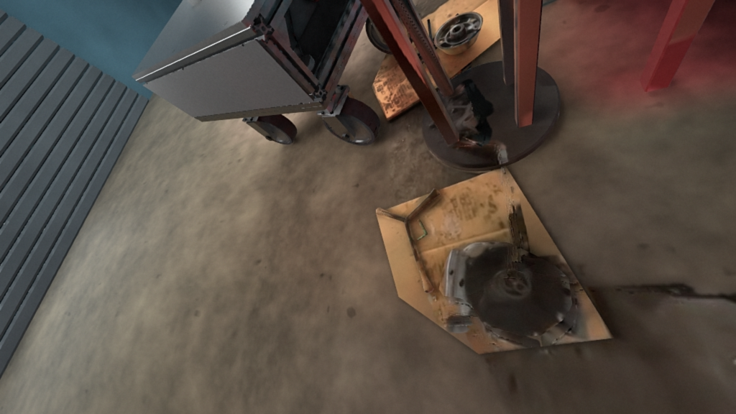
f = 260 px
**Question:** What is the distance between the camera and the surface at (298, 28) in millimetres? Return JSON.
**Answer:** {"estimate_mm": 624}

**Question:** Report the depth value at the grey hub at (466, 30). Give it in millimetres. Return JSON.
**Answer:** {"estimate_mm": 668}

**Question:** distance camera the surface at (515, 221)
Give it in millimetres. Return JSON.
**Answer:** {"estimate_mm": 461}

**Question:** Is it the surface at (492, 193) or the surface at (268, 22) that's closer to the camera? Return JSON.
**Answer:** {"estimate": "surface at (268, 22)"}

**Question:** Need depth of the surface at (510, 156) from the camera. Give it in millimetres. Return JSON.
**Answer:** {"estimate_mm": 500}

